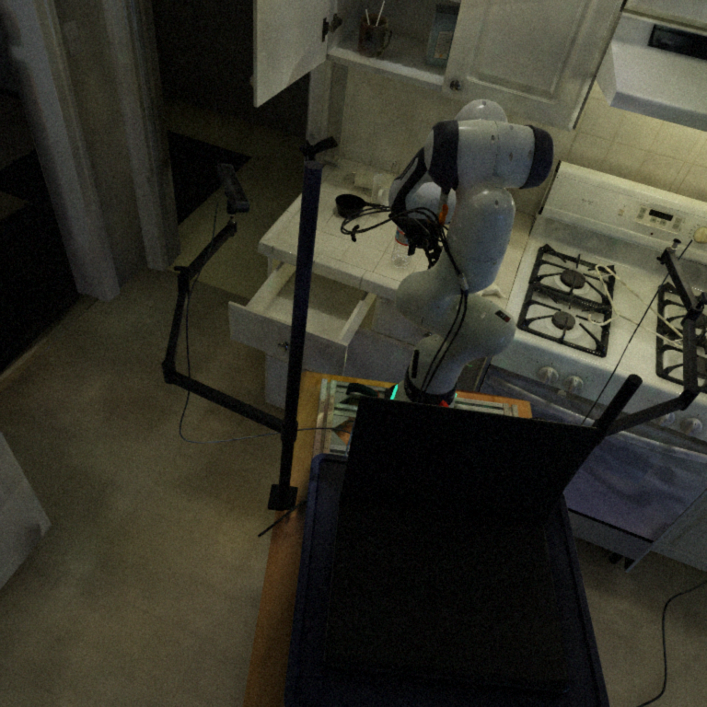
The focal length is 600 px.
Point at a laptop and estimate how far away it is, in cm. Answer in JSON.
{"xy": [429, 514], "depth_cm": 108.3}
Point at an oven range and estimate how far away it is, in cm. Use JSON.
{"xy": [622, 541], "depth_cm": 208.7}
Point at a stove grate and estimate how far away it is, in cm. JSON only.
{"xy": [537, 277], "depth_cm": 189.9}
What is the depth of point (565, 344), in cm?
172.3
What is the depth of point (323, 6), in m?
1.623
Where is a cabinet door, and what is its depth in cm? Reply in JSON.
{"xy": [280, 24], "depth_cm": 146.0}
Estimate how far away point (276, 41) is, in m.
1.476
